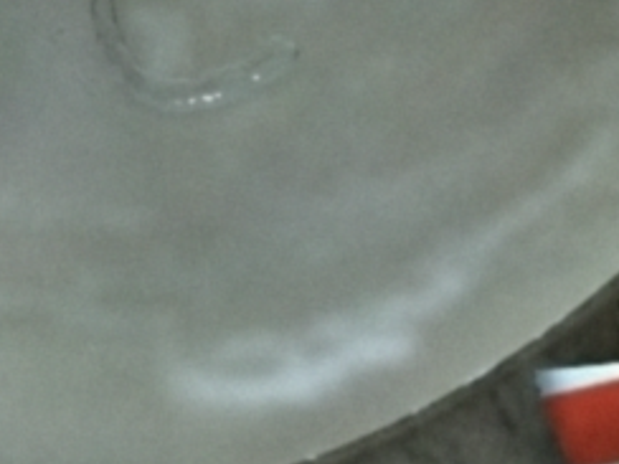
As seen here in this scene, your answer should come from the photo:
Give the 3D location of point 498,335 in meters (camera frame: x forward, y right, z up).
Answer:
(0.239, 0.037, -0.021)

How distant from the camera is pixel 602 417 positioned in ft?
0.59

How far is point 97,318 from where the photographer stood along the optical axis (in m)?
0.30

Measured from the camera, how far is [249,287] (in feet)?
0.99

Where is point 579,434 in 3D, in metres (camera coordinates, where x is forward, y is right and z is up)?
(0.180, 0.040, -0.030)

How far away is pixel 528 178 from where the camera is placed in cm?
29.5

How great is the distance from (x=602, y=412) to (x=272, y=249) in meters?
0.14

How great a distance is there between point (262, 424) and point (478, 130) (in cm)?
11.4

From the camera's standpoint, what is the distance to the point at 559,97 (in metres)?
0.31

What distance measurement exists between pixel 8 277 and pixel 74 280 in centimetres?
1.8

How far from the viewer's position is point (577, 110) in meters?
0.30

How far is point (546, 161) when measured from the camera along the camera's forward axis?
29.6 centimetres

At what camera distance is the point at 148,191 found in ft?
1.09

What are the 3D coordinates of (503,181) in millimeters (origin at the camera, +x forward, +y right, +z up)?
(299, 47, 12)

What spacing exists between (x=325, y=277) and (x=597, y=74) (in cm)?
8.4

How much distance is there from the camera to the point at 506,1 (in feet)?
1.11
